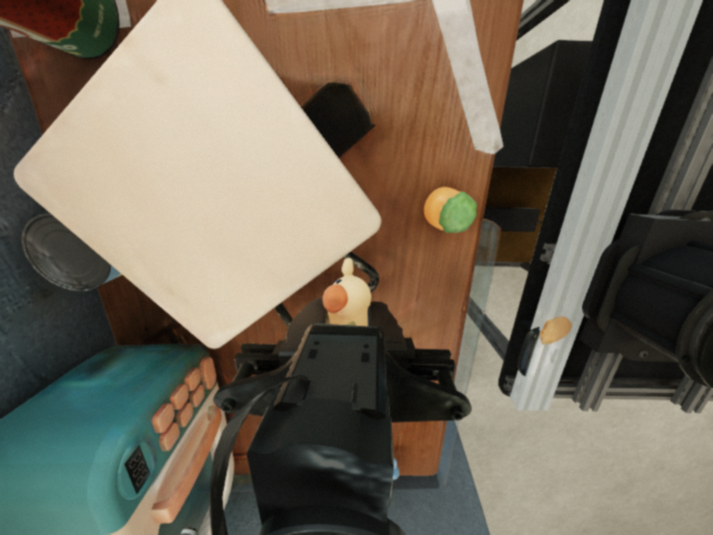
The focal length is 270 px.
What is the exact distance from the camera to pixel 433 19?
206mm

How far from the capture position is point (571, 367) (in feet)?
1.172

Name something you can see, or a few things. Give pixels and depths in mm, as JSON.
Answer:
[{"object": "cream box", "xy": [183, 127], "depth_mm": 141}, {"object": "orange green toy", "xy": [449, 203], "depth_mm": 216}]

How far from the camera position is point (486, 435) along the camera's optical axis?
1282mm

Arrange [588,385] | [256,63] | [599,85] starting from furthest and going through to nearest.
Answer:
[588,385] > [599,85] > [256,63]

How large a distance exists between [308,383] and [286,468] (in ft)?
0.060

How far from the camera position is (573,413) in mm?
1241

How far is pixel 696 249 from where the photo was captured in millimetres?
222

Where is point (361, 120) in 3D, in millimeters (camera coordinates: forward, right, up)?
(229, 4, 123)

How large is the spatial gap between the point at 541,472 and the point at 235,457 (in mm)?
1681

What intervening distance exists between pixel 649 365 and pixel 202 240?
1.749ft

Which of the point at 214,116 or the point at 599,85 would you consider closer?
the point at 214,116

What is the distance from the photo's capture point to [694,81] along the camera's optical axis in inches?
9.65

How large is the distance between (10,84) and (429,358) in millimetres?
364

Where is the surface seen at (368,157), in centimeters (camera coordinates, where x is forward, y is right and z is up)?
(24.0, 1.0, 9.7)

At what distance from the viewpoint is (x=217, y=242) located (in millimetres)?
163

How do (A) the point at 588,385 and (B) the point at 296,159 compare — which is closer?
(B) the point at 296,159

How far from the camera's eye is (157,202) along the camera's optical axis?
15.4cm
